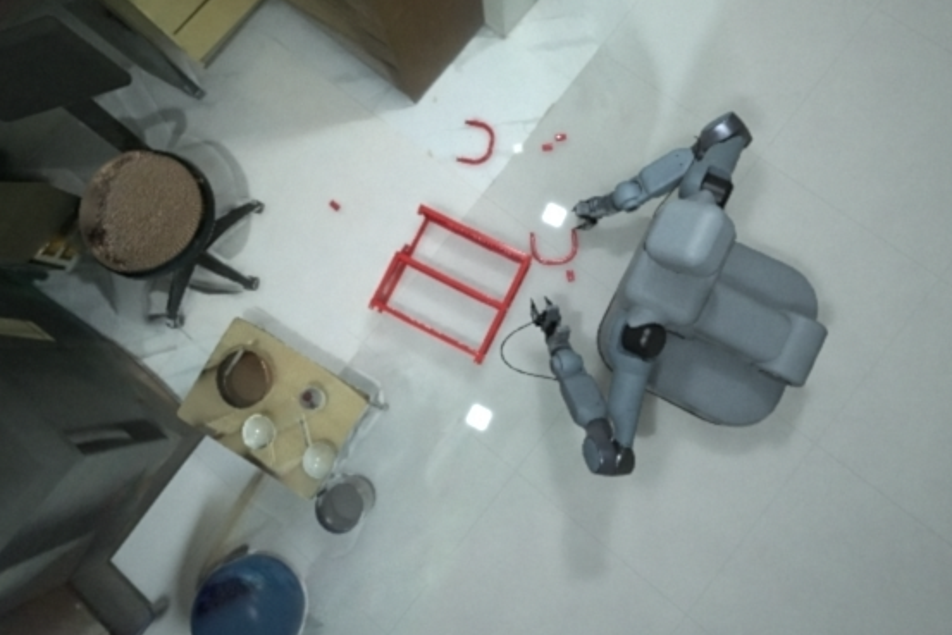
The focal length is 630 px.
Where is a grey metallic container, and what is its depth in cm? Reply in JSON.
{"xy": [341, 513], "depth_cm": 235.1}
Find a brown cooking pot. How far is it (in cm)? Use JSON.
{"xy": [253, 382], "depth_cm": 218.9}
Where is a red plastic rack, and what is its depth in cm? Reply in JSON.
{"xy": [501, 312], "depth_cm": 222.4}
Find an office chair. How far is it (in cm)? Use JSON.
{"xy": [171, 212], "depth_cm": 205.1}
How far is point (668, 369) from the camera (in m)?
2.057
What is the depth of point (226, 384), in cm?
215.9
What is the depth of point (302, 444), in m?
2.143
